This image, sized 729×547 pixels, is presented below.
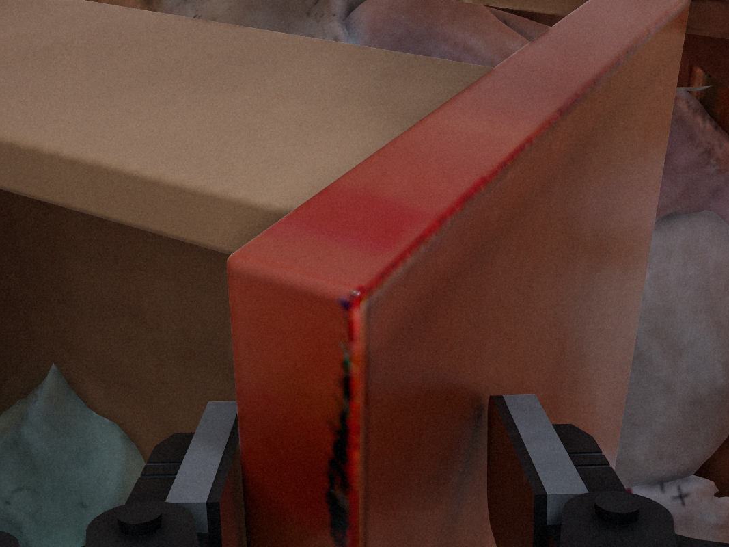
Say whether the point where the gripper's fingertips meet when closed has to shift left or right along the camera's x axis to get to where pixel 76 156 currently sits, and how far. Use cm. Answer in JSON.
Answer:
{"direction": "left", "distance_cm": 4.8}

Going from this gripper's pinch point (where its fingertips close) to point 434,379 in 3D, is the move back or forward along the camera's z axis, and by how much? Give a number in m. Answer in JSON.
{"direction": "back", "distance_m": 0.019}

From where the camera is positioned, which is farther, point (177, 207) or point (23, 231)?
point (23, 231)

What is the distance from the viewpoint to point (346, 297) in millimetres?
109

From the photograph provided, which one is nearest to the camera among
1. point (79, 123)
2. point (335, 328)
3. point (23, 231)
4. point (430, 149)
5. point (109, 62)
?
point (335, 328)

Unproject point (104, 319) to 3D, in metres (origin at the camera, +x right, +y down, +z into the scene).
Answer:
(-0.072, 0.013, 0.279)

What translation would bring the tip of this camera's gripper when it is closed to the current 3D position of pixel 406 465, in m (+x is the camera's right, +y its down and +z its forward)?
(0.004, -0.005, -0.020)

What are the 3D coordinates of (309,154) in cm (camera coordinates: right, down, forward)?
(-0.9, -1.9, 16.2)

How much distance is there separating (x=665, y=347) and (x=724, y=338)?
20mm

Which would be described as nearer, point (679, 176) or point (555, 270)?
point (555, 270)

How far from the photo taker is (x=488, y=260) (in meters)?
0.14

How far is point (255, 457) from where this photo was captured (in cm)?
12.8

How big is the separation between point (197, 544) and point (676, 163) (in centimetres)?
26.2

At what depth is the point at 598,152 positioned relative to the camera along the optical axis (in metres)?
0.18

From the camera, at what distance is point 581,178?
0.580 ft

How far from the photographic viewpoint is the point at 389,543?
135 millimetres

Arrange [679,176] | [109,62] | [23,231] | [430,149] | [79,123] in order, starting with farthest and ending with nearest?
[679,176] > [23,231] > [109,62] > [79,123] > [430,149]

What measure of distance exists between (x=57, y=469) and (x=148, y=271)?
0.08 metres

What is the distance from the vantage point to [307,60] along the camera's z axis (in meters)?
0.20

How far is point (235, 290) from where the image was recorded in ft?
0.38

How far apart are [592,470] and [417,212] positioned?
4.3 centimetres

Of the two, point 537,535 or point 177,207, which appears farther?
point 177,207

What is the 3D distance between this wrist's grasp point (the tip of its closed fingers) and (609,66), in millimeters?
82

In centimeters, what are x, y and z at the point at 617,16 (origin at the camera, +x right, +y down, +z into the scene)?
(5.1, -5.2, 20.5)

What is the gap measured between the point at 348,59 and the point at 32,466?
171 mm

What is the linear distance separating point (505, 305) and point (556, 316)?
3.3cm

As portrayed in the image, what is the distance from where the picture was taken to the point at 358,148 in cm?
16.4
